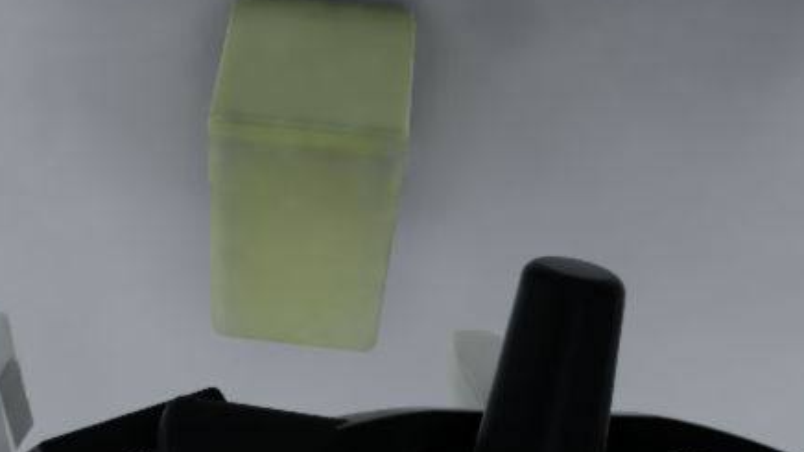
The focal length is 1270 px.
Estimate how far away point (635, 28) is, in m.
0.136
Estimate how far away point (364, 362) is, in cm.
19.3
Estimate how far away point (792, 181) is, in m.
0.151
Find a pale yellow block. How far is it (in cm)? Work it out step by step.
Position in the image: (321, 96)
Edge pixels: (208, 162), (401, 182)
Size in pixels = sqrt((401 - 208)^2 + (182 - 162)^2) = 194 px
True size: about 2.0 cm
Distance = focal length * true size / size in pixels = 1270 * 2.0 / 194 = 13.1 cm
